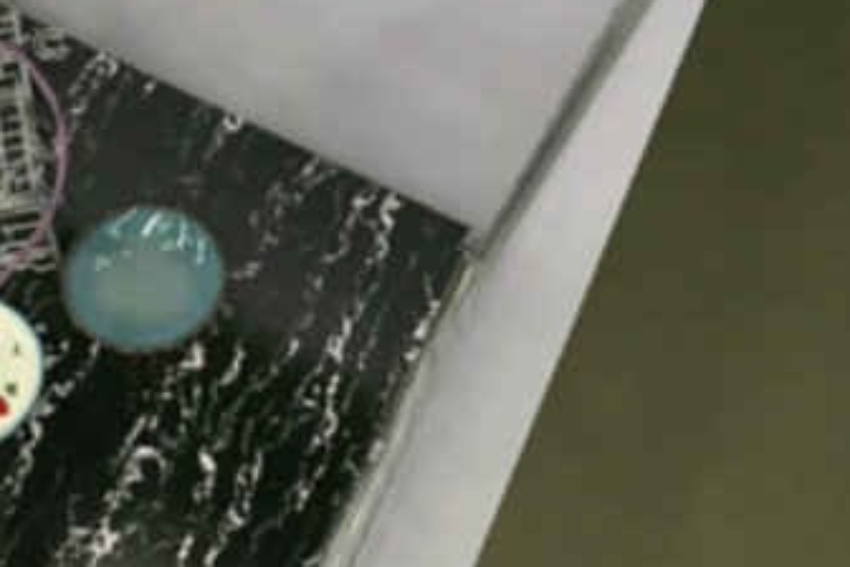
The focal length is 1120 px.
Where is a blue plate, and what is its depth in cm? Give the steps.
Position in the image: (125, 261)
Edges: (60, 279), (225, 279)
Span in pixels = 225 - 60 = 165 px
Real span ≈ 21.5 cm
Depth = focal length · real span / span in pixels = 1120 · 21.5 / 165 = 145.9 cm
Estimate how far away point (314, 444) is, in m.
1.474
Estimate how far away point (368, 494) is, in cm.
149.5
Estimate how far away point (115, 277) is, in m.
1.509
